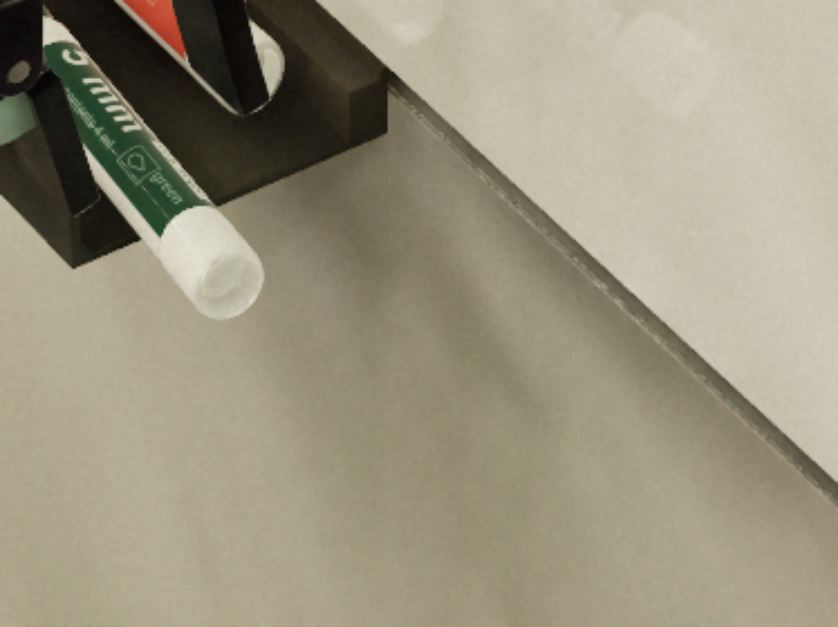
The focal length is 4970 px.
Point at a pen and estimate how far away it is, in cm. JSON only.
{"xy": [110, 126], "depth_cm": 105.3}
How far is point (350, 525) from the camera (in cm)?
118.0
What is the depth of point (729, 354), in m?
0.992
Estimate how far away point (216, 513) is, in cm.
124.7
